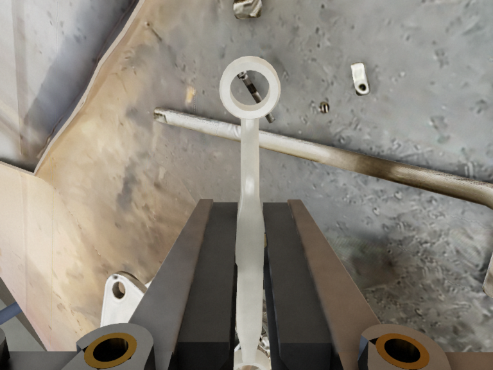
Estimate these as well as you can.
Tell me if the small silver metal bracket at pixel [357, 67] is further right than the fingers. yes
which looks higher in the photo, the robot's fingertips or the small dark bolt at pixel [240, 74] the small dark bolt at pixel [240, 74]
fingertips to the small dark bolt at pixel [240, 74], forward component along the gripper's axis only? 19.0 centimeters
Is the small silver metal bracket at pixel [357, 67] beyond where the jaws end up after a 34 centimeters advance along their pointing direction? no
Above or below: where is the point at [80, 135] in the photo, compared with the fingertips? above
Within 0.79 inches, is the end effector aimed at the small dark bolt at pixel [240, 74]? no
